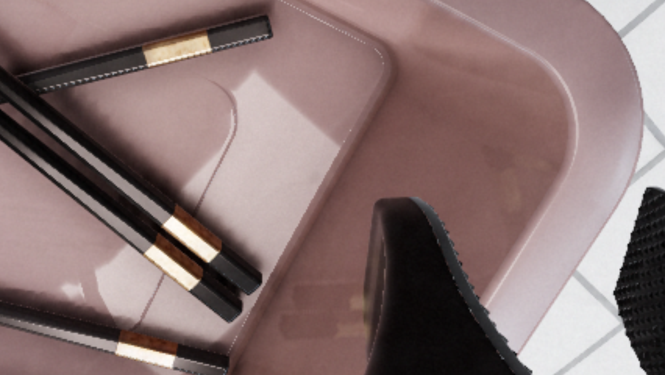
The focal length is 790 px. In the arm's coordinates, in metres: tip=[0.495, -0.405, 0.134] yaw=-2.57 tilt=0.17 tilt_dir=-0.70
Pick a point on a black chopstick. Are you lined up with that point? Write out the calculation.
Black chopstick: pixel (19, 313)
Where the gripper would land: (403, 68)
Gap right in the picture: about -0.118 m
Gap up in the picture: about -0.082 m
Picture right, in the arm's axes = (cos(yaw), sin(yaw)) = (cos(-2.57), sin(-2.57)) = (-0.841, -0.541)
Picture up, in the arm's axes = (-sin(yaw), cos(yaw)) = (0.541, -0.841)
Move = gap right * picture right + gap up * picture up = -0.118 * (-0.841, -0.541) + (-0.082) * (0.541, -0.841) = (0.055, 0.133) m
Goal = tip + move = (0.495, -0.405) + (0.055, 0.133) = (0.550, -0.272) m
Length of the move = sqrt(0.055^2 + 0.133^2) = 0.144 m
Lined up (within 0.02 m)? 0.144 >= 0.02, so no
